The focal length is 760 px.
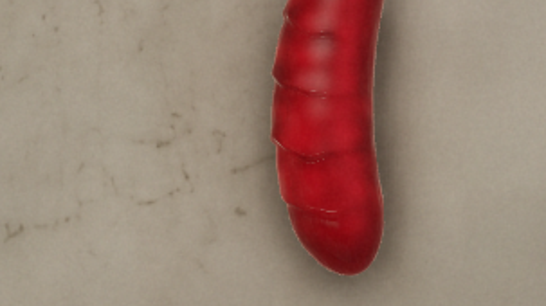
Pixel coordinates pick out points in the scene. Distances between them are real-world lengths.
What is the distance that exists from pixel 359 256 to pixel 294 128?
3.8cm

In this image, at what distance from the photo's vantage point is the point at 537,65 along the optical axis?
0.23 meters

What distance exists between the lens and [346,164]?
197 mm

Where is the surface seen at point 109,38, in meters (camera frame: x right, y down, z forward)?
(-0.048, -0.034, 0.236)

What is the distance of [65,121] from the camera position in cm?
23.3

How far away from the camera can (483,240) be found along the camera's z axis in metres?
0.22

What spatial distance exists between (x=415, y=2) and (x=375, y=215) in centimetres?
7.3

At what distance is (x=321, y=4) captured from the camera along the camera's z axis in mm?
204

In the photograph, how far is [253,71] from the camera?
0.23 m

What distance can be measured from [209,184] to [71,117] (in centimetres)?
4.5

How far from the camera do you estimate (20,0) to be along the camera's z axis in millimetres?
240

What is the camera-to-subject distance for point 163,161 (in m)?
0.23

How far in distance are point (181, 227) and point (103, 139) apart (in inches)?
1.37

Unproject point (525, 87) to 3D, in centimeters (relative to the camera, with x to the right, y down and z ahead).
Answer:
(7.7, -2.0, 22.5)

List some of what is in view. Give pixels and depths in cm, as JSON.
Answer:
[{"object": "red sausage", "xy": [319, 89], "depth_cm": 19.9}]
